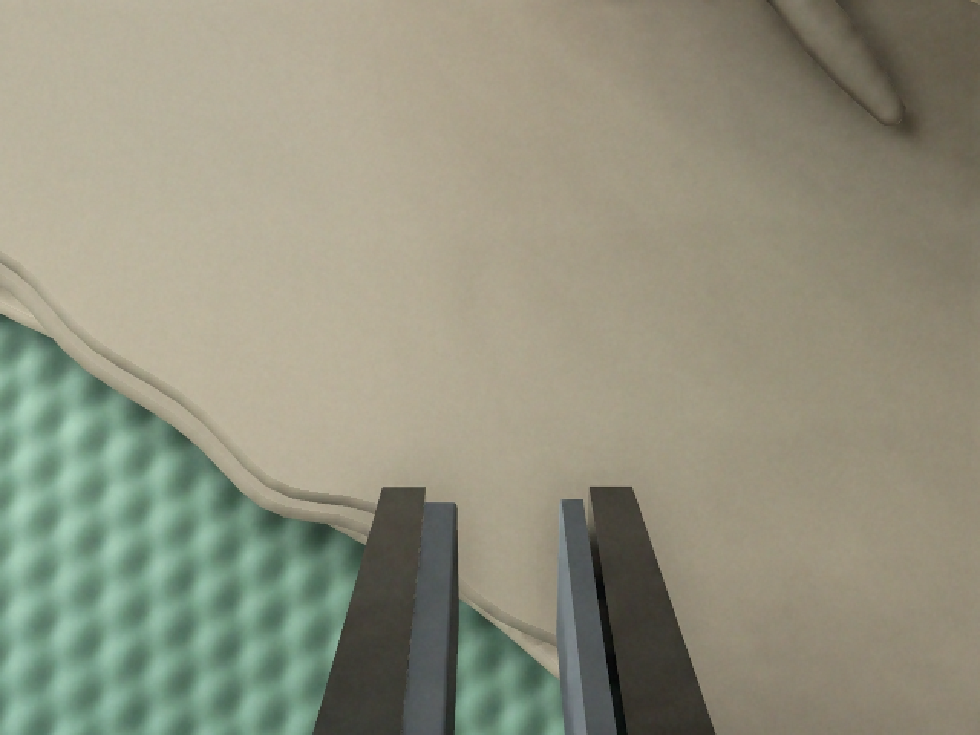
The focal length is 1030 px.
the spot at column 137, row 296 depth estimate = 14 cm.
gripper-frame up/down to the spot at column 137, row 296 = 1 cm up.
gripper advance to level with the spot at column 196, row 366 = 4 cm.
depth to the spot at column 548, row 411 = 14 cm.
